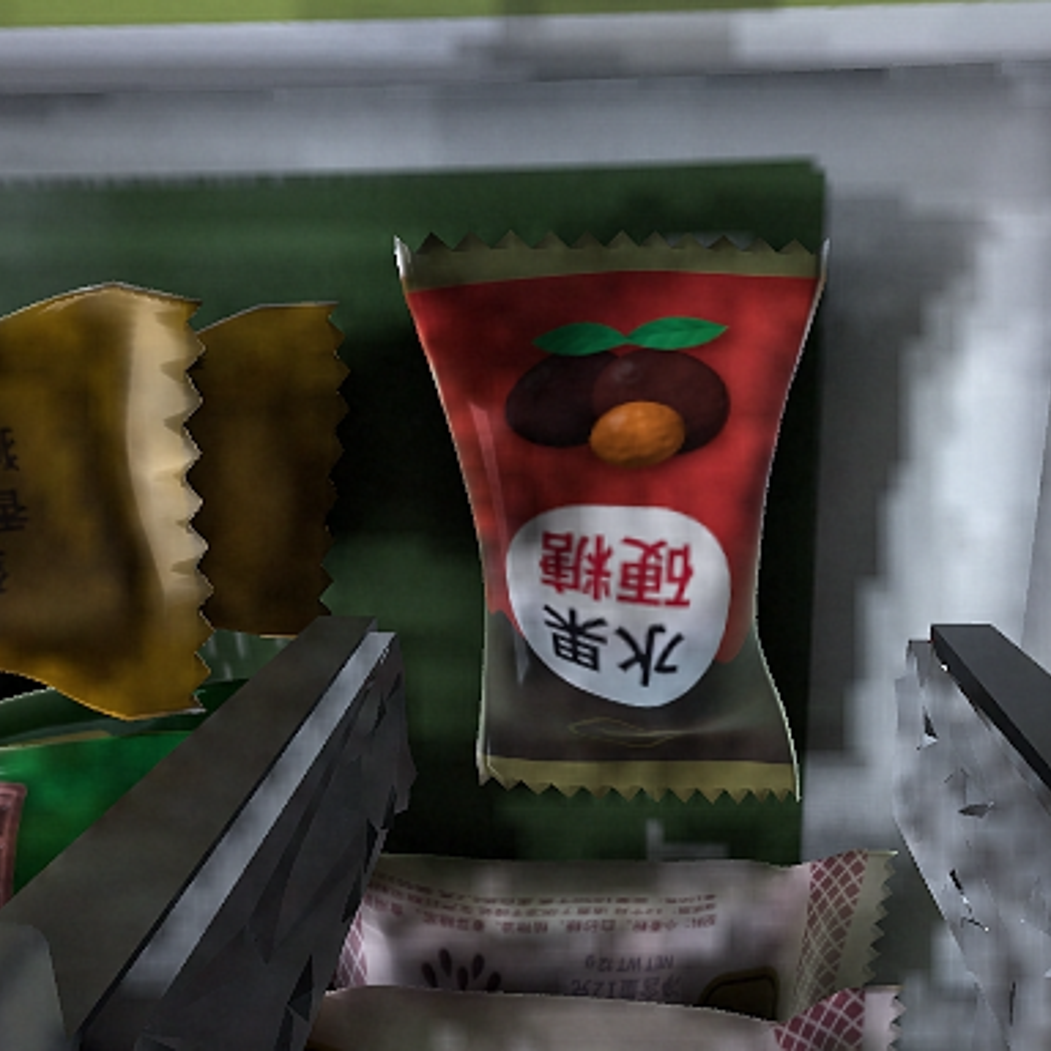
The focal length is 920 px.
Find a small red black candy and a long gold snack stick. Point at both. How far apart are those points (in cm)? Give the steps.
Small red black candy: pixel (546, 357), depth ~ 9.4 cm
Long gold snack stick: pixel (86, 592), depth ~ 8.0 cm
Difference across the image ~ 4.6 cm
Depth difference = 9.4 - 8.0 = 1.4 cm
Total distance = sqrt(difference across the image**2 + depth difference**2) = sqrt(4.6**2 + 1.4**2) = 4.8 cm
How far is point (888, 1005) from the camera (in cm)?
9.9
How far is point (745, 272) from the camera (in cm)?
8.9
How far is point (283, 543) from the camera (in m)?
0.10
